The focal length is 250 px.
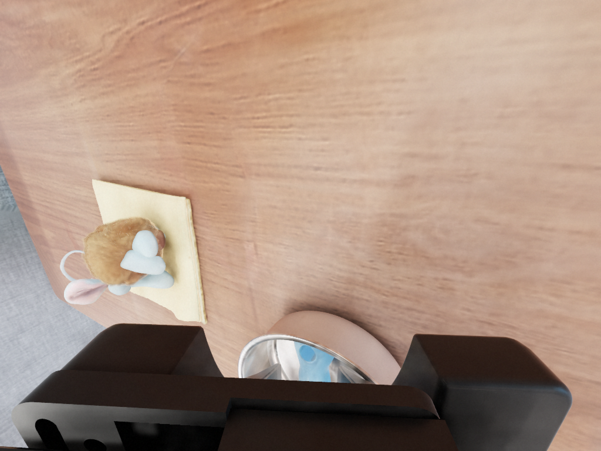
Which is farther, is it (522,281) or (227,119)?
(227,119)

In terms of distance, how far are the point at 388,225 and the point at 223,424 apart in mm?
94

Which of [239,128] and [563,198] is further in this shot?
[239,128]

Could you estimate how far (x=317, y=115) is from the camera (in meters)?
0.109

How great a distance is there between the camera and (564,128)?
7.6 centimetres

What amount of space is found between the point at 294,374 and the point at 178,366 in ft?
0.500

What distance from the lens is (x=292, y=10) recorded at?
9.9 centimetres

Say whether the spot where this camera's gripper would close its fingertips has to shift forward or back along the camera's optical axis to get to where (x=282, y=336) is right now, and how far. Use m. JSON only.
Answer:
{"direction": "back", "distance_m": 0.024}

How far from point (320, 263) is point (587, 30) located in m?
0.118

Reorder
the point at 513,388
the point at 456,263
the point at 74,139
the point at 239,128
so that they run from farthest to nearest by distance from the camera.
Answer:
the point at 74,139 > the point at 239,128 > the point at 456,263 > the point at 513,388

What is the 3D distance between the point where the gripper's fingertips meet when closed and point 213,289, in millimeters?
87

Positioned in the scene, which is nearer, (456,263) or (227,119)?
(456,263)

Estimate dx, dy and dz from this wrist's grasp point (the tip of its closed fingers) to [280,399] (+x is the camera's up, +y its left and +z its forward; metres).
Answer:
(0.060, 0.008, -0.110)

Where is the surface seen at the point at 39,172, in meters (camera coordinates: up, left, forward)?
(0.053, 0.264, 0.256)

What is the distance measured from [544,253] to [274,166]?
112 millimetres

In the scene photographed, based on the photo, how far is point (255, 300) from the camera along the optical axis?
6.59 inches

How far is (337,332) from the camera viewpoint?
124mm

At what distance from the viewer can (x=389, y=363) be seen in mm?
122

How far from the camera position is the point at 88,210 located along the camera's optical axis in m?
0.233

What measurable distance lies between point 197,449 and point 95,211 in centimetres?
25.6

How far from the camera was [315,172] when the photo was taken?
11.8 centimetres

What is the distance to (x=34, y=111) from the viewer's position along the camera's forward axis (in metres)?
0.219

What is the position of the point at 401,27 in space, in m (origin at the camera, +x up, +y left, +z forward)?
(0.067, -0.034, 0.086)

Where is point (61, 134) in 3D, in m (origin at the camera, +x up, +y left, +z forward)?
(0.075, 0.198, 0.211)

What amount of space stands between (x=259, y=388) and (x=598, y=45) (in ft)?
0.381

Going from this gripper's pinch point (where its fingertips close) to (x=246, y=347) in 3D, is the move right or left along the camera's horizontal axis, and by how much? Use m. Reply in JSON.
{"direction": "left", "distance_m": 0.034}

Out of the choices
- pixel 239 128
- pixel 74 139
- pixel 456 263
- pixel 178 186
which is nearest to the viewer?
pixel 456 263
